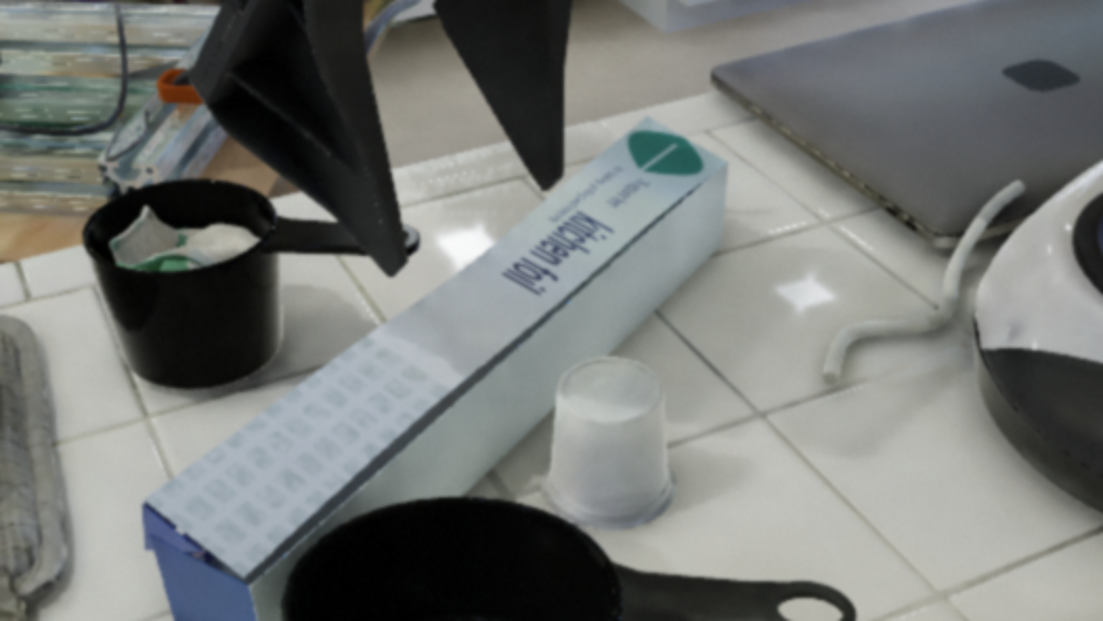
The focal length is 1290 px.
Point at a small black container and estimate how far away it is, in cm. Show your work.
Location: (219, 311)
Opposite edges: (200, 178), (264, 365)
Size in pixels = √((264 - 200)² + (365 - 178)²) = 198 px
Physical size ≈ 8.6 cm
Depth = focal length · physical size / size in pixels = 1290 · 8.6 / 198 = 56.0 cm
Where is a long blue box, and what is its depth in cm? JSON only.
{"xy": [282, 494], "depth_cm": 41.5}
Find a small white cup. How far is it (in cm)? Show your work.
Location: (607, 441)
Opposite edges: (609, 356), (609, 530)
Size in pixels = 530 - 356 = 174 px
Physical size ≈ 6.4 cm
Depth = focal length · physical size / size in pixels = 1290 · 6.4 / 174 = 47.4 cm
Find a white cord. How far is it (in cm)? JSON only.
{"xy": [990, 210], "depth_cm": 59.5}
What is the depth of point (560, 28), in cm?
42.6
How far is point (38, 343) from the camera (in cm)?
56.6
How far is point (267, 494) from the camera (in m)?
0.41
